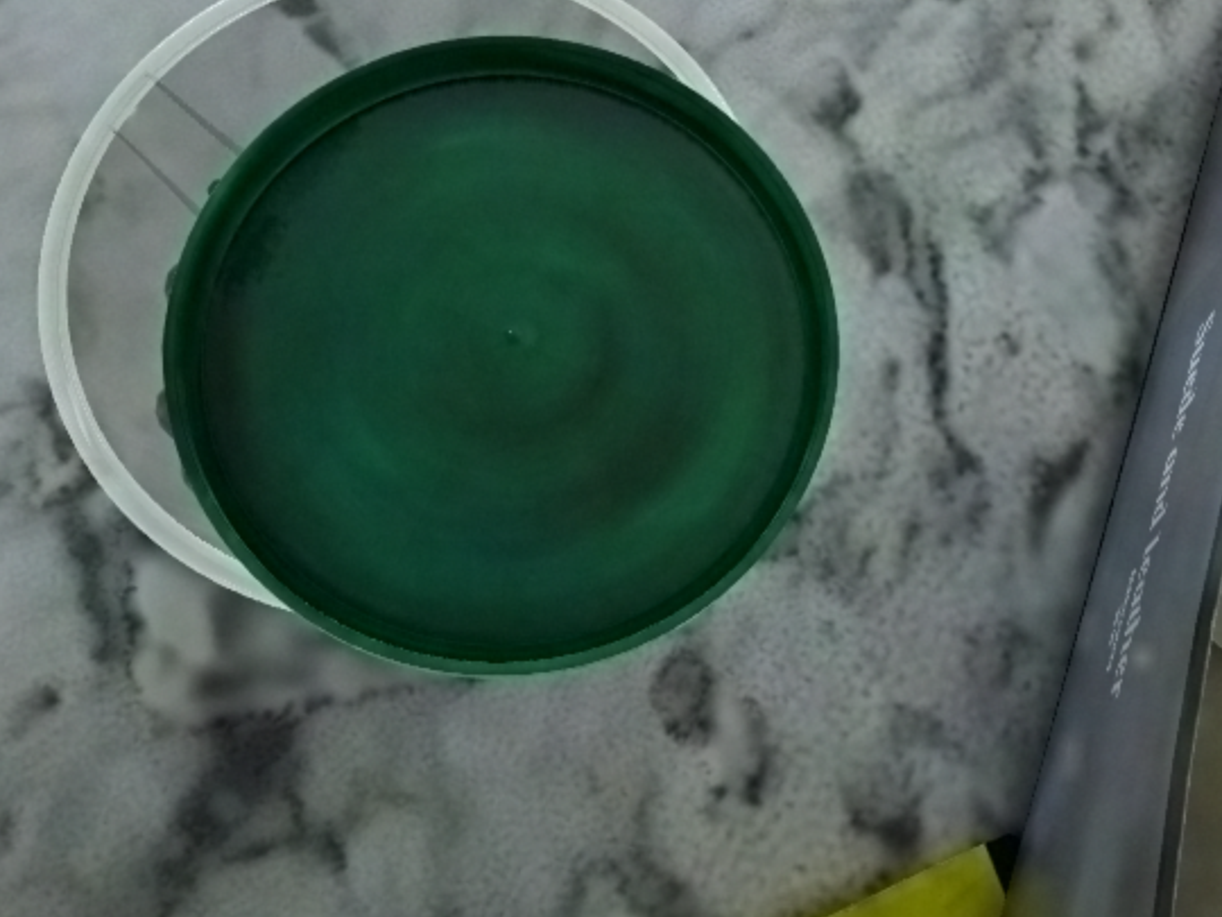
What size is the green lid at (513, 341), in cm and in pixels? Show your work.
Physical span ≈ 8.8 cm
Edges: (267, 588), (735, 120)
Span in pixels = √((735 - 267)² + (588 - 120)²) = 662 px
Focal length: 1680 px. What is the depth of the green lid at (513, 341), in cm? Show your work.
Depth = focal length · physical span / span in pixels = 1680 · 8.8 / 662 = 22.3 cm
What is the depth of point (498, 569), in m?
0.21
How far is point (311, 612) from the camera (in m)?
0.20
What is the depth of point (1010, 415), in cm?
36.6
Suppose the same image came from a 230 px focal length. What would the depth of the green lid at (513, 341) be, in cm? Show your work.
Depth = focal length · physical span / span in pixels = 230 · 8.8 / 662 = 3.1 cm
